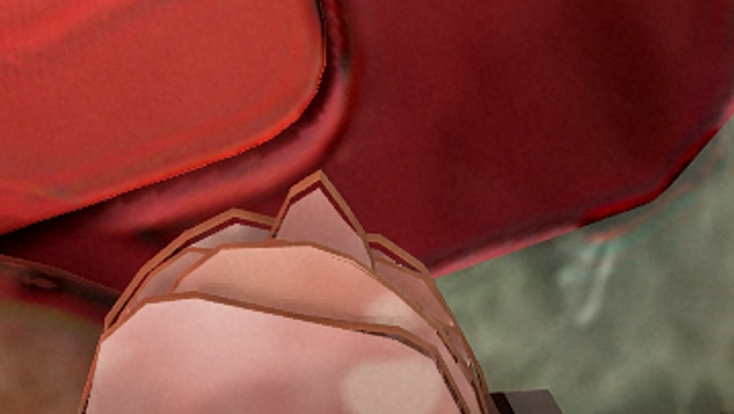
The sausage slice at pixel x=316, y=216 lies at a distance from point x=402, y=412 of about 1 inch.
The distance between the lens and point x=452, y=154 is 9 inches.
Comparing point x=509, y=154 and the sausage slice at pixel x=316, y=216, the more distant object is point x=509, y=154.
Of point x=700, y=365 and point x=402, y=412, the more distant from the viewpoint is point x=700, y=365.
Point x=523, y=74 is at a depth of 9 inches.
The camera's distance to point x=683, y=140 comes out to 10 inches.
Going straight from point x=712, y=371 to point x=509, y=154 covers 2 inches.
